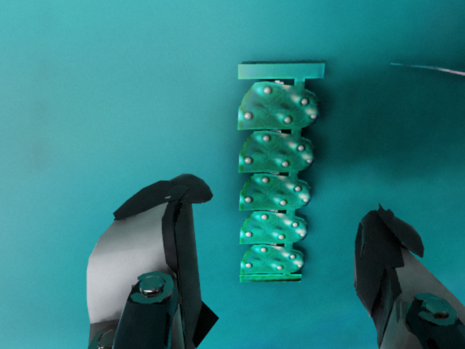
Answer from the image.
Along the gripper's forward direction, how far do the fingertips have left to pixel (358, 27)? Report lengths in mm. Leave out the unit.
36
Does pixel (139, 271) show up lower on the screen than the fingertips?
yes
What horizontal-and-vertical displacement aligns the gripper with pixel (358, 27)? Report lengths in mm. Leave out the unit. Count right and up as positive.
[32, 67]
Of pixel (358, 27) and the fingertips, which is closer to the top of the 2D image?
pixel (358, 27)
